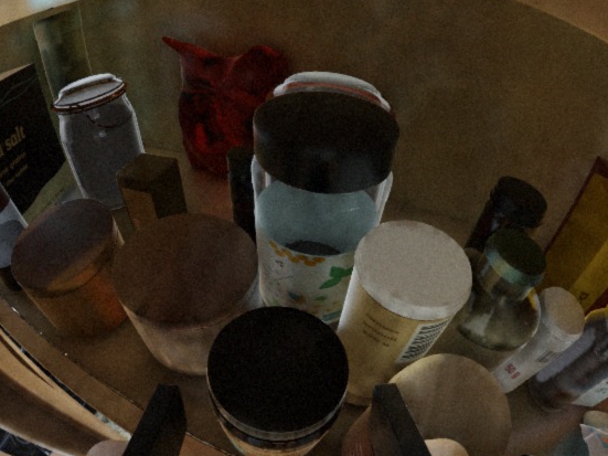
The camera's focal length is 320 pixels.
Operator: Relative to my fingertips, how far to the side is the round lidded container at (78, 237)?
Robot: About 13.8 centimetres to the left.
Operator: Left/right offset of the round container at (177, 283) with respect to the end effector?
Robot: 5.4 centimetres to the left, approximately.
Operator: The round lidded container at (78, 237): still ahead of the fingertips after they advance 20 centimetres in the direction they face? Answer yes or no.
Robot: No
Operator: Sideways and up-down adjustment to point the claw at point (540, 61)?
Robot: 21.8 centimetres to the right and 18.4 centimetres up, then it's aligned.
Operator: Should the TCP slide left or right to align with point (412, 381)?
Robot: Pretty sure it's right.
Operator: How far to the side of the end effector does point (220, 234) lie?
Robot: Just about 3.5 centimetres to the left.
